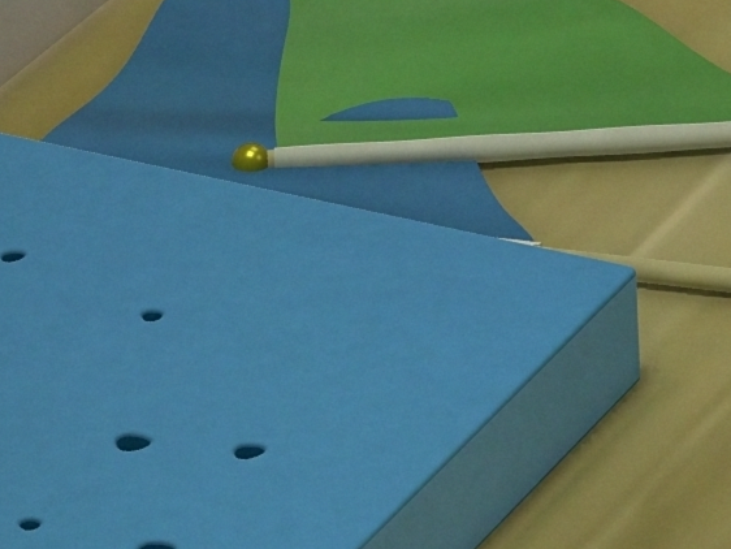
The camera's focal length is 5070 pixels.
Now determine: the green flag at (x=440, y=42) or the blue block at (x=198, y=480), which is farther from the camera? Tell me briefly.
That would be the green flag.

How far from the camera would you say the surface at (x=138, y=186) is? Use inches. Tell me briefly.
The surface at (x=138, y=186) sits about 44.9 inches away.

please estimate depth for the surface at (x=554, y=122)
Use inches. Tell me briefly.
I'd say 47.6 inches.

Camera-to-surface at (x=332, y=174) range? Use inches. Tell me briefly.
It's about 46.9 inches away.

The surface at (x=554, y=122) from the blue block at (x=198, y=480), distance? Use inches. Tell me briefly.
Roughly 8.5 inches.

